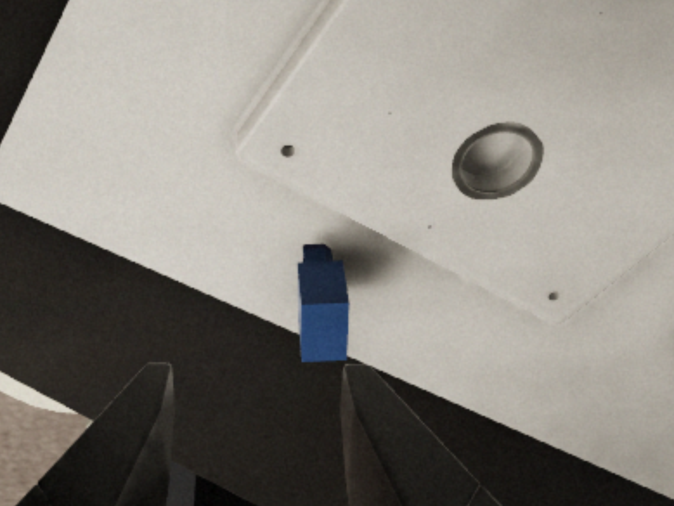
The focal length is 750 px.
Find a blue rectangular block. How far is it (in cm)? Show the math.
Location: (319, 290)
Opposite edges: (324, 244), (324, 360)
Size in the image = 360 - 244 = 116 px
Real size ≈ 3.2 cm
Depth = focal length · real size / size in the image = 750 · 3.2 / 116 = 20.7 cm
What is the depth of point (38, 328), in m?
0.236
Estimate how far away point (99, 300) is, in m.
0.229
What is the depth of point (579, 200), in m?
0.188
